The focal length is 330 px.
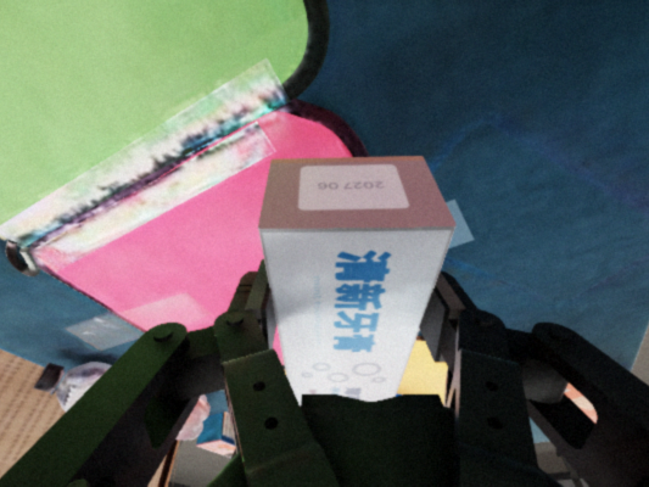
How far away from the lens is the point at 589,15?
17.0 centimetres

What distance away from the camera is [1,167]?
0.216 meters

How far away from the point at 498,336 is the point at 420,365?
0.381m

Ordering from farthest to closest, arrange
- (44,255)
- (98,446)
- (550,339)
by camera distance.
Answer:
(44,255) > (550,339) > (98,446)

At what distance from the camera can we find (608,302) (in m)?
0.348

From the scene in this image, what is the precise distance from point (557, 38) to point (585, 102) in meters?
0.048

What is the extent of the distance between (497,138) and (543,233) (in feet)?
0.362

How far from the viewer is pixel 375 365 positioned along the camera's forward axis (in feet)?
0.491

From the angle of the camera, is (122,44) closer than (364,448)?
No

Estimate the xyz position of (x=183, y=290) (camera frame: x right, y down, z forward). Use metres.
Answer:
(-0.138, 0.046, 0.313)

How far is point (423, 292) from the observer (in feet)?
0.372

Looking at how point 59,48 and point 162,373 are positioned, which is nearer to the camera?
point 162,373

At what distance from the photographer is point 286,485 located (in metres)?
0.047

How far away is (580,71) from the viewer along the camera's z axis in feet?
0.619

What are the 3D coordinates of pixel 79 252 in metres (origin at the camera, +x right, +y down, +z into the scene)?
(-0.210, 0.008, 0.273)

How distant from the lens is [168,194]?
9.21 inches

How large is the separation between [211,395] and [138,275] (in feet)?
0.943
